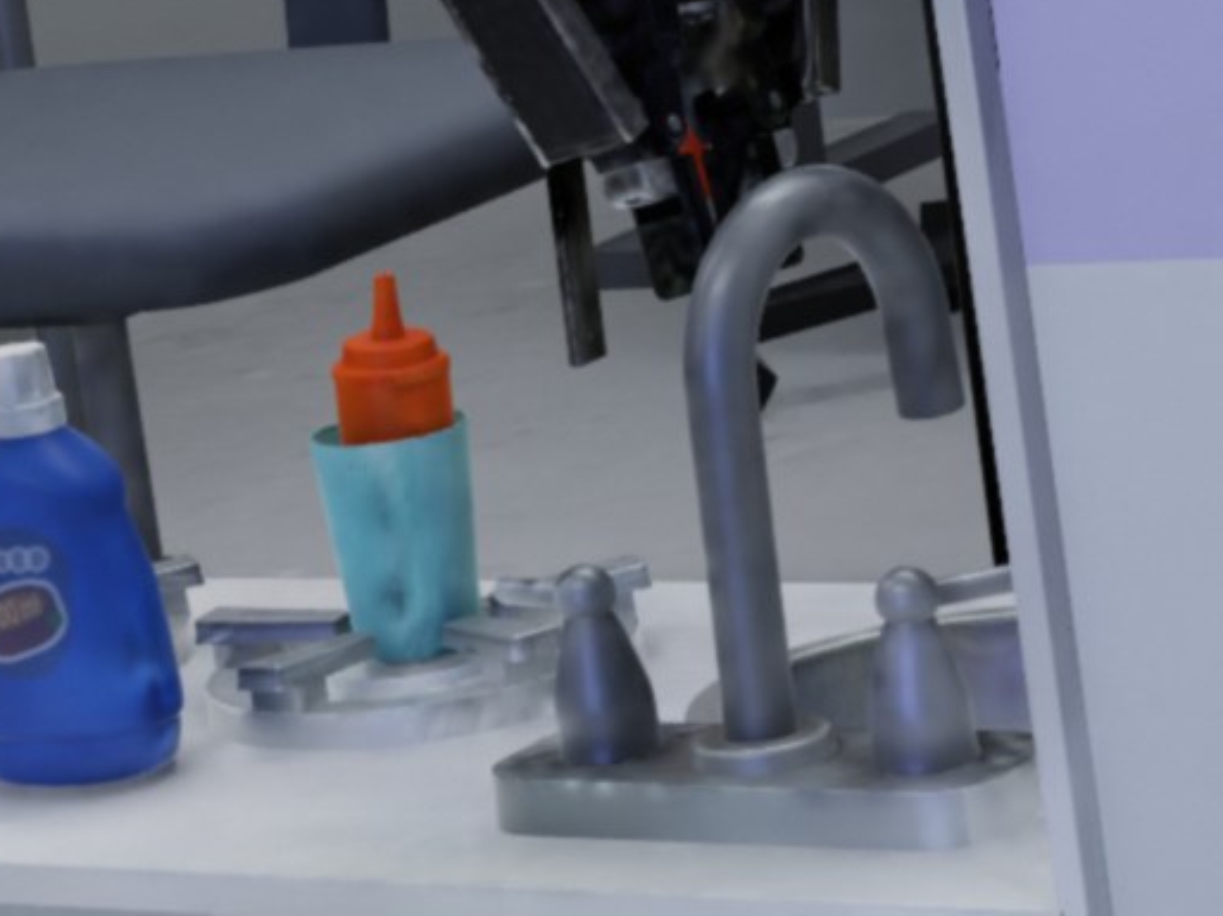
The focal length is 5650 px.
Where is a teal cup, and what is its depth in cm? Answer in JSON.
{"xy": [419, 519], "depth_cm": 166.7}
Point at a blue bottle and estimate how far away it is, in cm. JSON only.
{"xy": [46, 553], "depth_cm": 162.3}
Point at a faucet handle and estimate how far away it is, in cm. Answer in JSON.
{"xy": [596, 705], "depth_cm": 151.5}
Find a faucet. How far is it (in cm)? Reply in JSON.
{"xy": [750, 576], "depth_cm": 148.4}
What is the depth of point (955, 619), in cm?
167.3
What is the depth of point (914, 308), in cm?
152.9
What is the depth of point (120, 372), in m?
2.887
